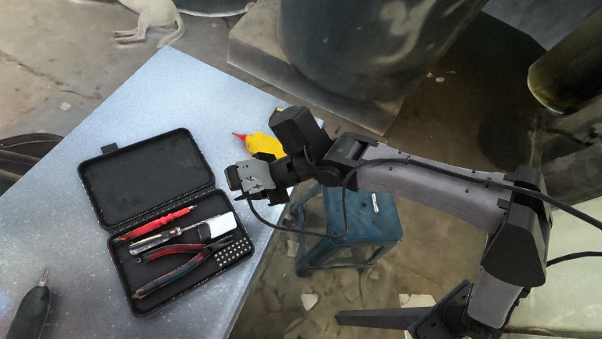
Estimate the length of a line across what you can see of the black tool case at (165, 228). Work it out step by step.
Real size: about 36.4 cm
Edges: (121, 147), (198, 289)
Size in the image = sqrt((198 - 121)^2 + (289 - 147)^2) = 162 px
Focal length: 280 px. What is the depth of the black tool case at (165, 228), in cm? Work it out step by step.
Depth = focal length * real size / size in the image = 280 * 36.4 / 162 = 62.9 cm
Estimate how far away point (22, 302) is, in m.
0.464
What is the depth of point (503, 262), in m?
0.339
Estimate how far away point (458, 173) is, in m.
0.341
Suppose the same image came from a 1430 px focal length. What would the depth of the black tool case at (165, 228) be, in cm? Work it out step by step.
Depth = focal length * real size / size in the image = 1430 * 36.4 / 162 = 321.3 cm
